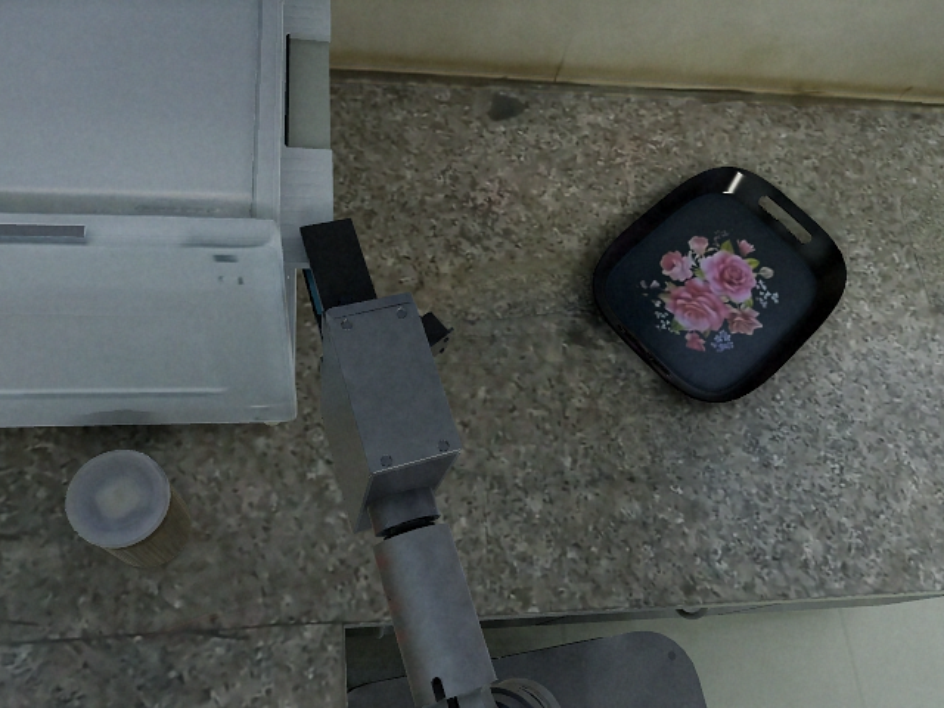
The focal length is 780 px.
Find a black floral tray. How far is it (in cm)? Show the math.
Location: (729, 300)
Edges: (647, 209), (793, 355)
Apparent size = sqrt((793 - 647)^2 + (355 - 209)^2) = 206 px
True size ≈ 21.4 cm
Distance from the camera = focal length * true size / apparent size = 780 * 21.4 / 206 = 81.0 cm
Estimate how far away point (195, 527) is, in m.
0.66
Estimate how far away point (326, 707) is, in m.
0.62
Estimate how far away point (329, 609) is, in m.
0.65
